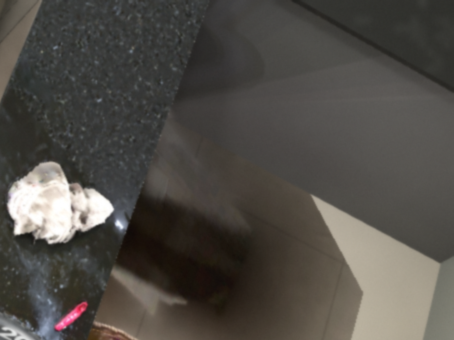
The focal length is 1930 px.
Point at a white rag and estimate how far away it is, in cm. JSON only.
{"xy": [54, 206], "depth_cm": 449.1}
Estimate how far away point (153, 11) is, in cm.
487.2
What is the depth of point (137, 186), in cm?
467.3
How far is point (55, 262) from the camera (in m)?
4.50
